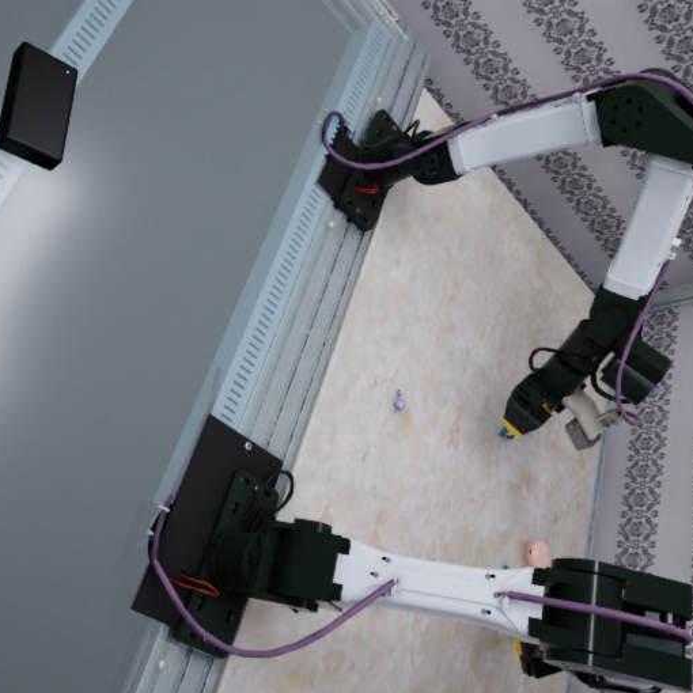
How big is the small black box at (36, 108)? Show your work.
True size ≈ 11.2 cm
Edge pixels: (26, 160), (48, 53)
Size in pixels = sqrt((48 - 26)^2 + (160 - 53)^2) = 109 px
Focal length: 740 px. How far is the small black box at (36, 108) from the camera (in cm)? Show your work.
Depth = focal length * true size / size in pixels = 740 * 11.2 / 109 = 76.0 cm
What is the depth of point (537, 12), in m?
1.14
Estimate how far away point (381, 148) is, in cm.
104.6
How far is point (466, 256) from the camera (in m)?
1.25
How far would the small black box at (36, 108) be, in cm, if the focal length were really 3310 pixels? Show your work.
Depth = focal length * true size / size in pixels = 3310 * 11.2 / 109 = 340.1 cm
